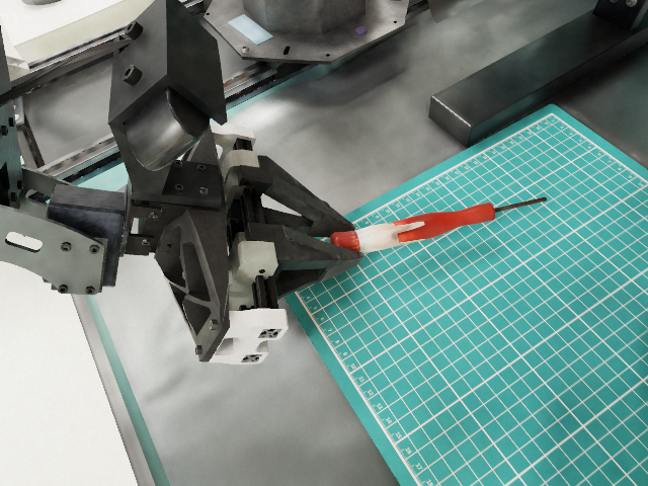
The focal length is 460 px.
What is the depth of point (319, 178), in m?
0.396
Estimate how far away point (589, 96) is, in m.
0.419
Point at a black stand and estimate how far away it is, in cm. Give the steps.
Location: (614, 33)
Edge pixels: (529, 43), (557, 93)
Size in the image = sqrt((557 - 529)^2 + (93 - 43)^2) = 57 px
Actual size ≈ 5.6 cm
Depth = focal length * actual size / size in the image = 460 * 5.6 / 57 = 45.2 cm
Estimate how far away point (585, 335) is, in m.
0.299
